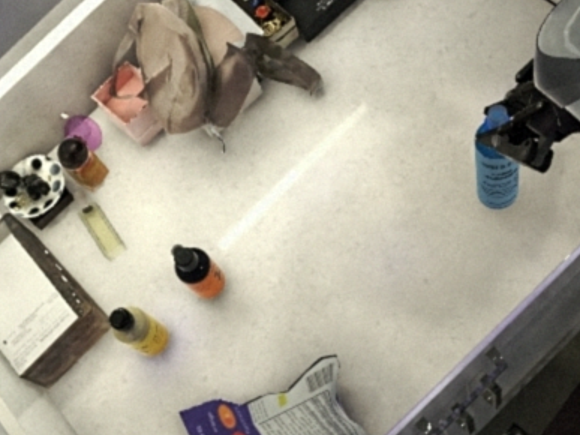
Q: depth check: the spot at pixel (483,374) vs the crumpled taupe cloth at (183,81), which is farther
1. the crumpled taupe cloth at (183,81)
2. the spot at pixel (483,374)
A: 2
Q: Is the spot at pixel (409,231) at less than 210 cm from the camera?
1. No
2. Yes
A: 2
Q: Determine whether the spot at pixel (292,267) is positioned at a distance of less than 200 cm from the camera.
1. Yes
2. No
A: 1
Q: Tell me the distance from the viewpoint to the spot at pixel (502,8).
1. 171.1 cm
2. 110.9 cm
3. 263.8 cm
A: 2
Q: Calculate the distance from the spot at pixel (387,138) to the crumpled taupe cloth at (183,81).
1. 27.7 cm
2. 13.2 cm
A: 1
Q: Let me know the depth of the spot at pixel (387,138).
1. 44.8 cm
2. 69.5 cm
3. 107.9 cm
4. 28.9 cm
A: 3
